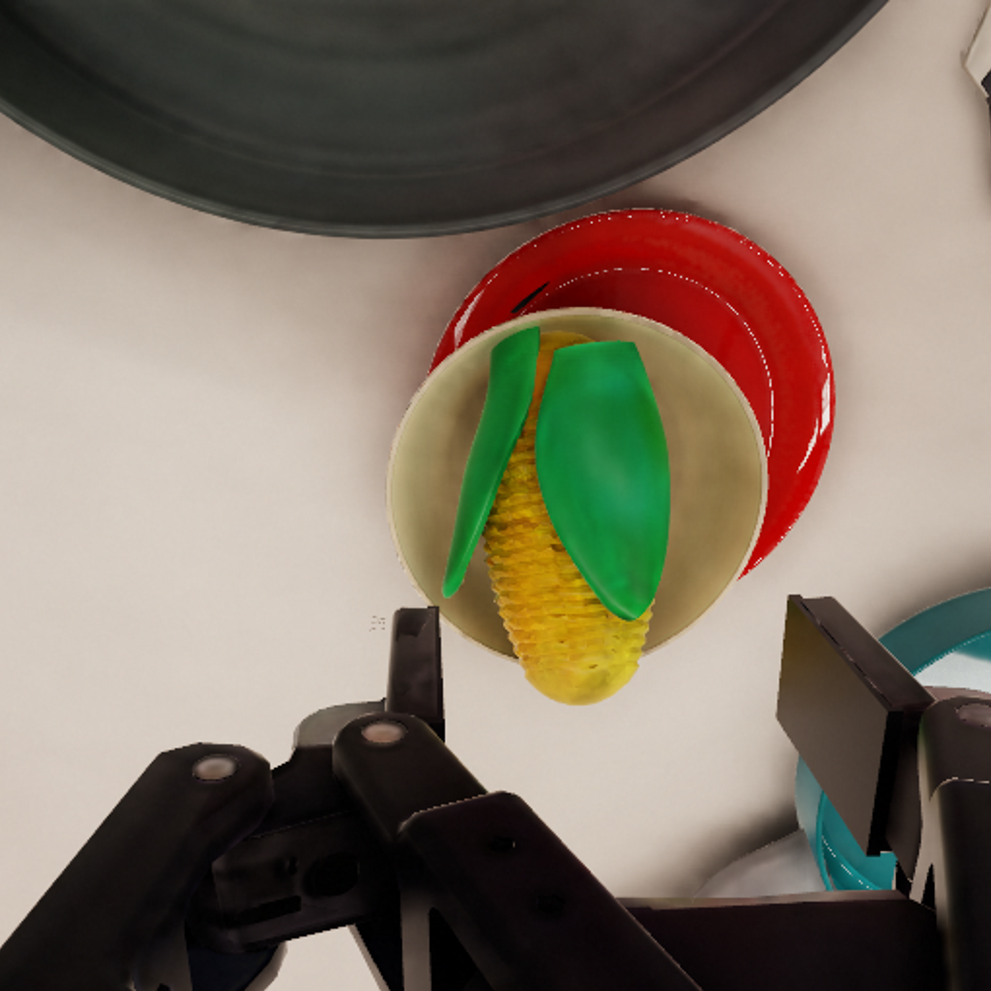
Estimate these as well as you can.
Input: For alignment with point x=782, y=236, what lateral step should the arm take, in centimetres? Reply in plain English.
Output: The sideways correction needed to align the end effector with point x=782, y=236 is 5.4 centimetres to the right.
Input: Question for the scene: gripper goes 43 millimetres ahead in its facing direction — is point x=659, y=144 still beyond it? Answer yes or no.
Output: yes
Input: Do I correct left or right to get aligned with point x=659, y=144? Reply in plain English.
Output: In this image, point x=659, y=144 sits on the gripper's right.
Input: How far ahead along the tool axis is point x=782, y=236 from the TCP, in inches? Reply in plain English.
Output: Along the tool axis, point x=782, y=236 sits beyond the tool tip by 4.2 inches.
